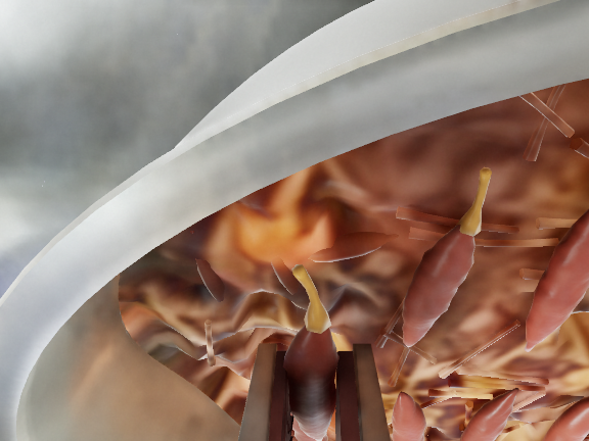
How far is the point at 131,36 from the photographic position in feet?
0.482

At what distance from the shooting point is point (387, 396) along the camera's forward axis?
166 mm

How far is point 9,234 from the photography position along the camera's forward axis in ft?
0.668

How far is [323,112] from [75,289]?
39 mm

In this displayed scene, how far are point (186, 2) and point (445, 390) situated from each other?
0.420 feet

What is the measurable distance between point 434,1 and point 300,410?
7.7 centimetres

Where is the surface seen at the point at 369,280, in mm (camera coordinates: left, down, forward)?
(-17, 14, 126)

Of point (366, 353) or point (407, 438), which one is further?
point (407, 438)

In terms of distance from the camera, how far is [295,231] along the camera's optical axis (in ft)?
0.377

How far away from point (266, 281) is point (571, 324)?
8.4 cm

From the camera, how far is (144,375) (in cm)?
16.2

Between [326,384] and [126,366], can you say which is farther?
[126,366]

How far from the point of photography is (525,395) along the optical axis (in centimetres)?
16.3

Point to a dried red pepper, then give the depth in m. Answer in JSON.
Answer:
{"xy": [320, 355], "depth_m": 0.095}

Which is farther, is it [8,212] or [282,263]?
[8,212]

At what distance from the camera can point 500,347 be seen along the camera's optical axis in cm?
14.5

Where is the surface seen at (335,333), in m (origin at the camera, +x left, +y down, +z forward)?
(-0.011, 0.031, 0.151)

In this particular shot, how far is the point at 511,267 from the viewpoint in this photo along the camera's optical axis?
12.1 centimetres
